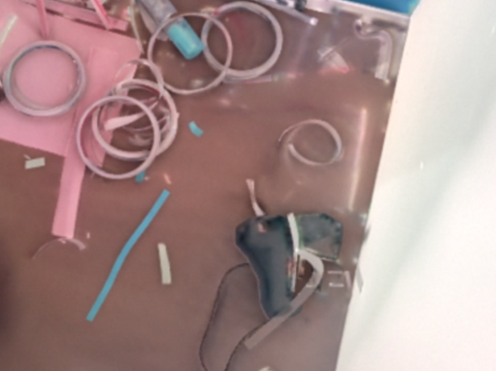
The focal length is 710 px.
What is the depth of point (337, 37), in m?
0.795
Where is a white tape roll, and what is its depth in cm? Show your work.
Pixel: (107, 99)
Edges: (88, 107), (147, 167)
Size in pixels = sqrt((147 - 88)^2 + (167 - 107)^2) = 84 px
Physical size: about 8.9 cm
Depth = focal length * physical size / size in pixels = 710 * 8.9 / 84 = 75.2 cm
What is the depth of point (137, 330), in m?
0.712
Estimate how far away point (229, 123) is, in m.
0.769
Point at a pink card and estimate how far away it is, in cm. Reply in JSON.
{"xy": [98, 44], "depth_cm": 79.0}
